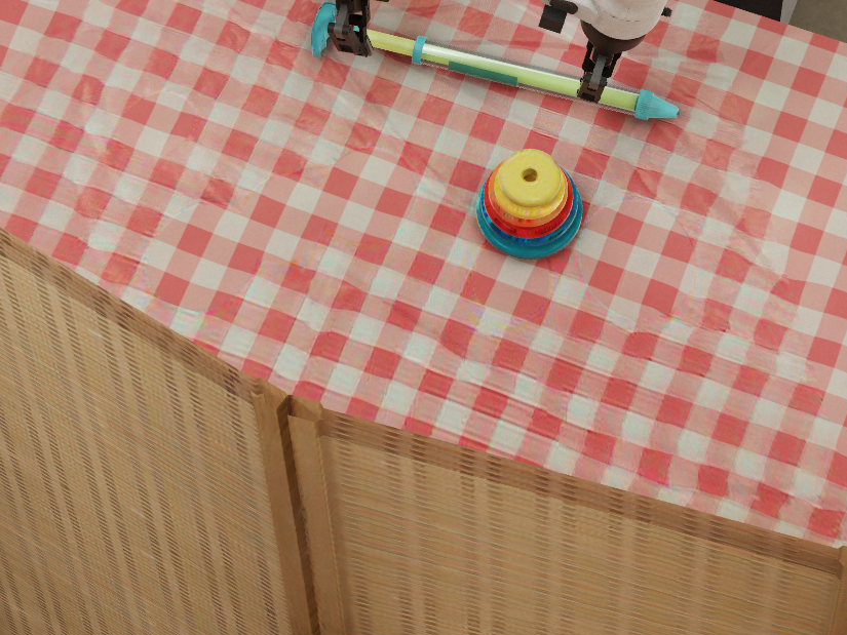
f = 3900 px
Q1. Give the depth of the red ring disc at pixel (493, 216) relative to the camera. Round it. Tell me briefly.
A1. The depth is 4.3 meters.

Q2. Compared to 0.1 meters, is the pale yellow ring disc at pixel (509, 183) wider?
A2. no

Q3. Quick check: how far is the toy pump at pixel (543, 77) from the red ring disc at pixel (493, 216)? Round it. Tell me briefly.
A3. Straight line: 0.2 meters.

